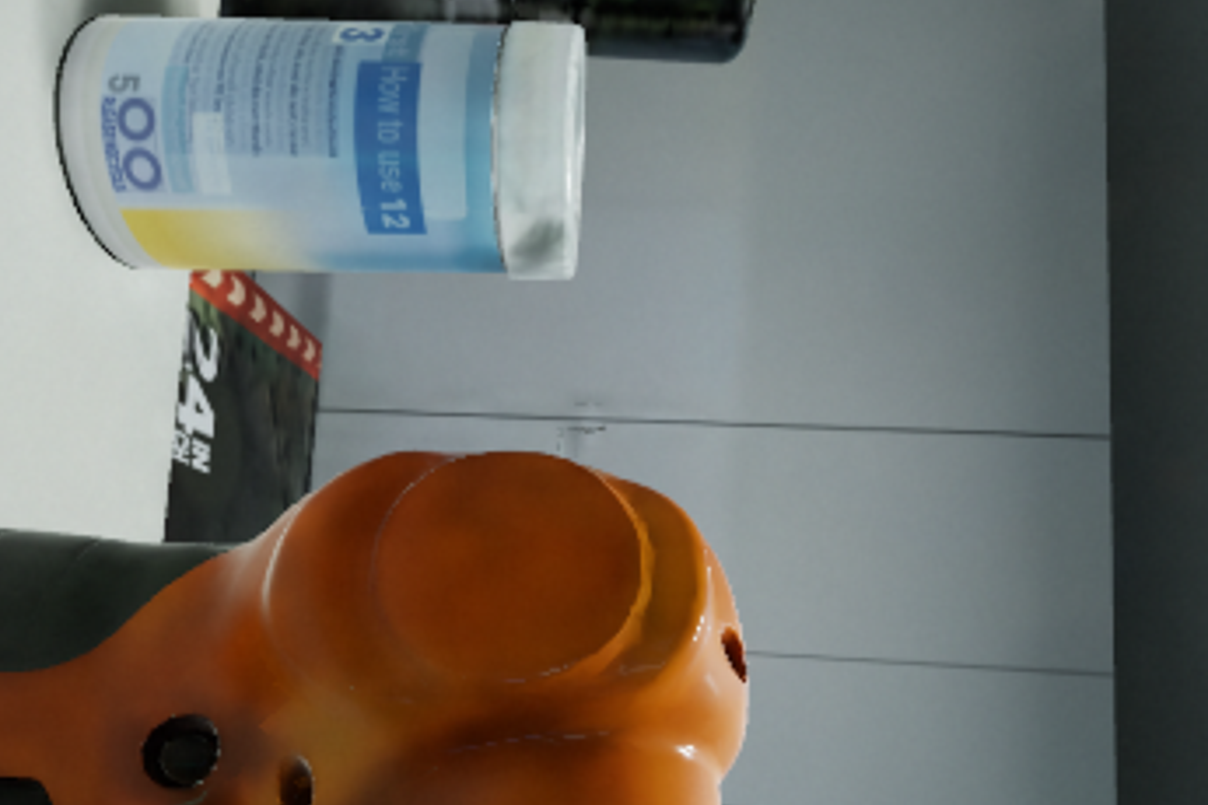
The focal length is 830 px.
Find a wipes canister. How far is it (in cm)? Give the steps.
Pixel: (348, 180)
Endpoints: (56, 141), (496, 148)
Span in pixels = sqrt((496 - 56)^2 + (148 - 141)^2) = 440 px
Physical span: about 18.0 cm
Distance from the camera = focal length * physical span / span in pixels = 830 * 18.0 / 440 = 34.0 cm
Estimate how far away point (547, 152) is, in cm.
32.7
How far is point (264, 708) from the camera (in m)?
0.109
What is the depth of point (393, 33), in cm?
34.0
